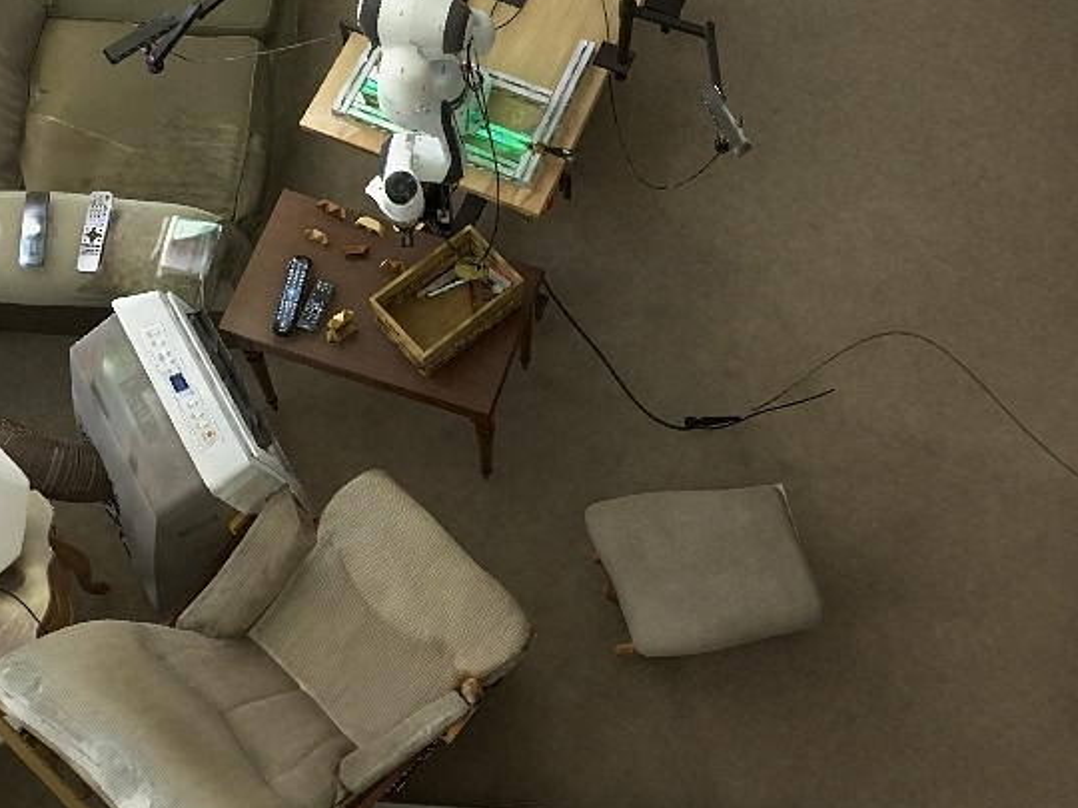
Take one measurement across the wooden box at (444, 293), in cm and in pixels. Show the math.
True span ≈ 21.7 cm
Opposite edges: (420, 261), (477, 337)
Apparent span = sqrt((477 - 420)^2 + (337 - 261)^2) = 95 px
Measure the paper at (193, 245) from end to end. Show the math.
True span ≈ 14.9 cm
Opposite edges: (165, 240), (229, 253)
Apparent span = sqrt((229 - 165)^2 + (253 - 240)^2) = 65 px
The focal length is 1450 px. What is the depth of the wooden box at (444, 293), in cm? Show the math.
Distance = focal length * true span / apparent span = 1450 * 21.7 / 95 = 331.2 cm
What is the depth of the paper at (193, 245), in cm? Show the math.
Distance = focal length * true span / apparent span = 1450 * 14.9 / 65 = 332.4 cm
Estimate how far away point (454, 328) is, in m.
3.364
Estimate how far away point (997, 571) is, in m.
3.787
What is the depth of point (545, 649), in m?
3.642
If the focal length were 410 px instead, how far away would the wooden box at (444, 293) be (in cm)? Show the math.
Distance = focal length * true span / apparent span = 410 * 21.7 / 95 = 93.7 cm
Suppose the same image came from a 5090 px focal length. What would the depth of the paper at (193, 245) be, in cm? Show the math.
Distance = focal length * true span / apparent span = 5090 * 14.9 / 65 = 1166.8 cm
